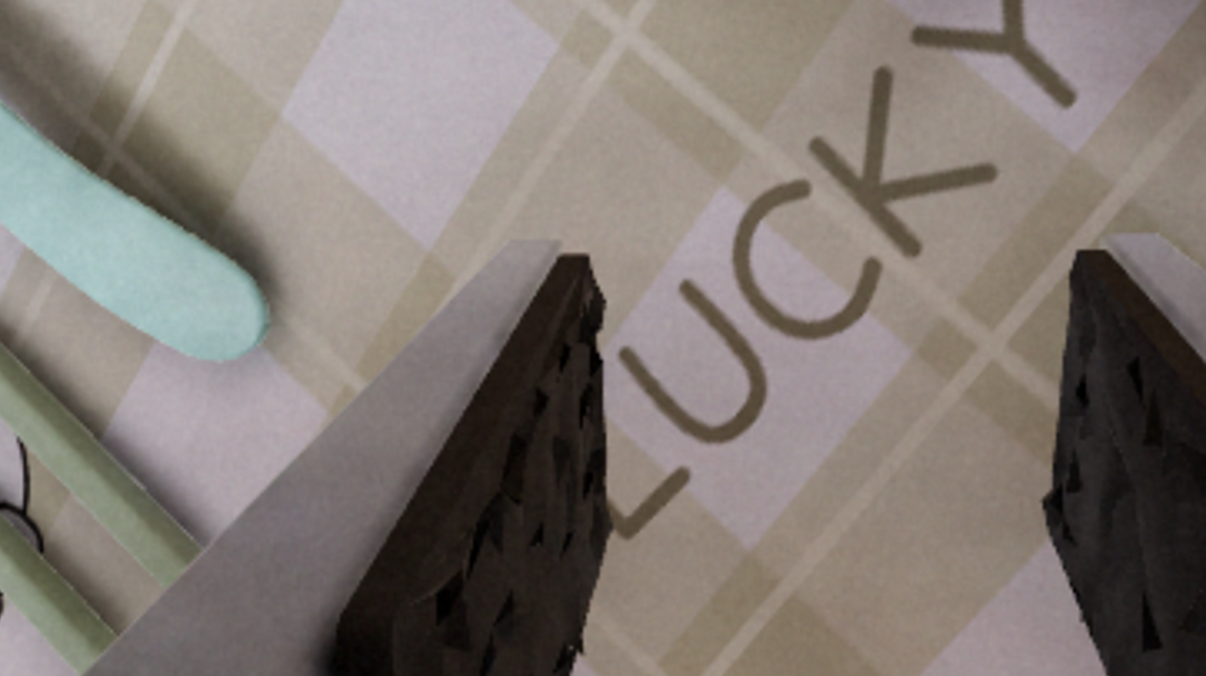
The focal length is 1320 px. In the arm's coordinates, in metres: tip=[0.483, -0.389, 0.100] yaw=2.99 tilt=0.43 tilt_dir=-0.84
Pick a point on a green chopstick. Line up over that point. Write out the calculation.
Green chopstick: pixel (91, 631)
Spot straight below the gripper: (1004, 343)
Error right in the picture ~ -0.148 m
Error up in the picture ~ -0.049 m
Picture right, in the arm's axes = (cos(yaw), sin(yaw)) = (cos(2.99), sin(2.99)) = (-0.989, 0.151)
Picture up, in the arm's axes = (-sin(yaw), cos(yaw)) = (-0.151, -0.989)
Move = error right * picture right + error up * picture up = -0.148 * (-0.989, 0.151) + (-0.049) * (-0.151, -0.989) = (0.154, 0.026) m
Goal = tip + move = (0.483, -0.389) + (0.154, 0.026) = (0.637, -0.363) m
Distance to move = sqrt(0.154**2 + 0.026**2) = 0.156 m
Lined up already (within 0.02 m)? 0.156 >= 0.02, so no
